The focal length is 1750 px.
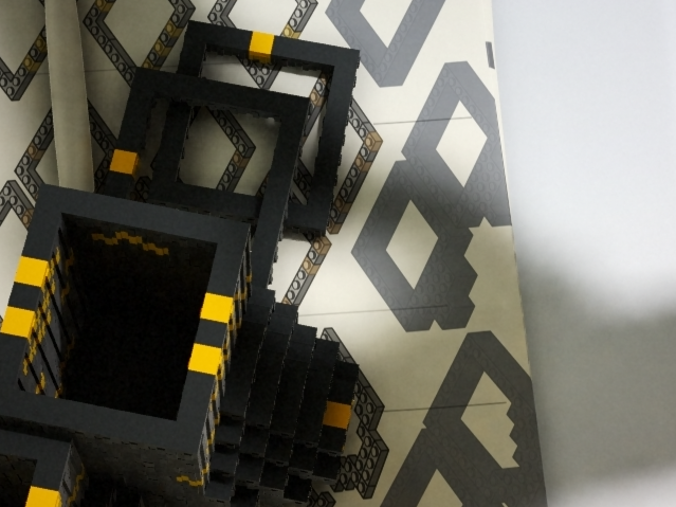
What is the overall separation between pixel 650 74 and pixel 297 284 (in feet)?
0.445

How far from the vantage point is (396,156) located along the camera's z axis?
550 mm

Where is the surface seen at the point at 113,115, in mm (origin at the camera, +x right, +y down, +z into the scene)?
(-70, -43, 551)

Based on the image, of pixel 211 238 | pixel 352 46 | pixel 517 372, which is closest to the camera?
pixel 211 238

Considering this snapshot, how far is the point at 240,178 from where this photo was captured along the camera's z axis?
0.545 metres

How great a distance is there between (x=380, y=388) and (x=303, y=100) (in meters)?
0.092

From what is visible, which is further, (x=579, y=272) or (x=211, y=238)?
(x=579, y=272)

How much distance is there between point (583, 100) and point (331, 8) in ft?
0.284

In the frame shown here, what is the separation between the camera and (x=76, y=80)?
54.5cm

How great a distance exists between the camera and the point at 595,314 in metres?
0.536

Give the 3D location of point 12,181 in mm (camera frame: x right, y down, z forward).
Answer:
(-101, -22, 542)

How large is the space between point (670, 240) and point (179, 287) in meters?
0.158

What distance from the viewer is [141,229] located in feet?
1.487

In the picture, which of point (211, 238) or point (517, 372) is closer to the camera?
point (211, 238)

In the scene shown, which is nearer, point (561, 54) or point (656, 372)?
point (656, 372)

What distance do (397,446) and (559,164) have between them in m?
0.106

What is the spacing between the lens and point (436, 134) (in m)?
0.552

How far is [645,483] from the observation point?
51.9 centimetres

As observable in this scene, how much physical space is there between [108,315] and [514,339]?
12.2 cm

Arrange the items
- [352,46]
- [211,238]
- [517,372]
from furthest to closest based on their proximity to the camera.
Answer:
[352,46] → [517,372] → [211,238]

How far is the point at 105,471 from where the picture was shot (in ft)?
1.556

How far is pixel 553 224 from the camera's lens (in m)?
0.546

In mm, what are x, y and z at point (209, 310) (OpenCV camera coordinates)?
(-33, 15, 445)
